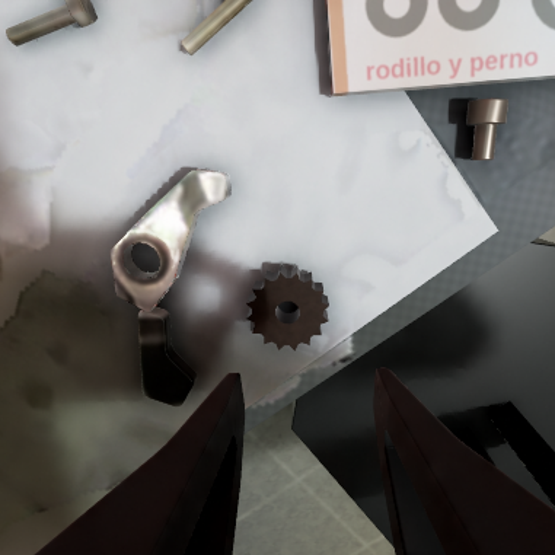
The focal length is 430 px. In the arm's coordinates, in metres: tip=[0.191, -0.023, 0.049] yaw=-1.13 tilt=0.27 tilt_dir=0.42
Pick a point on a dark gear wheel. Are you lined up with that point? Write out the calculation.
Dark gear wheel: at (305, 322)
Spot straight below the gripper: (306, 315)
Error right in the image ≈ 0.000 m
Error up in the image ≈ -0.003 m
Image right, in the arm's axes = (cos(yaw), sin(yaw)) = (cos(-1.13), sin(-1.13)) = (0.427, -0.904)
Image up, in the arm's axes = (-sin(yaw), cos(yaw)) = (0.904, 0.427)
Move = error right × image right + error up × image up = 0.000 × (0.427, -0.904) + (-0.003) × (0.904, 0.427) = (-0.003, -0.001) m
Goal = tip + move = (0.191, -0.023) + (-0.003, -0.001) = (0.188, -0.024) m
Distance to move = √((-0.003)² + (-0.001)²) = 0.003 m
Lined up (within 0.02 m)? 0.003 < 0.02, so yes
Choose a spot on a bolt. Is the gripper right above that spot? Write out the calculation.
Bolt: at (26, 31)
Spot straight below the gripper: (306, 315)
Error right in the image ≈ -0.089 m
Error up in the image ≈ 0.100 m
Image right, in the arm's axes = (cos(yaw), sin(yaw)) = (cos(-1.13), sin(-1.13)) = (0.427, -0.904)
Image up, in the arm's axes = (-sin(yaw), cos(yaw)) = (0.904, 0.427)
Move = error right × image right + error up × image up = -0.089 × (0.427, -0.904) + 0.100 × (0.904, 0.427) = (0.052, 0.123) m
Goal = tip + move = (0.191, -0.023) + (0.052, 0.123) = (0.243, 0.100) m
Distance to move = √(0.052² + 0.123²) = 0.134 m
Lined up (within 0.02 m)? 0.134 ≥ 0.02, so no
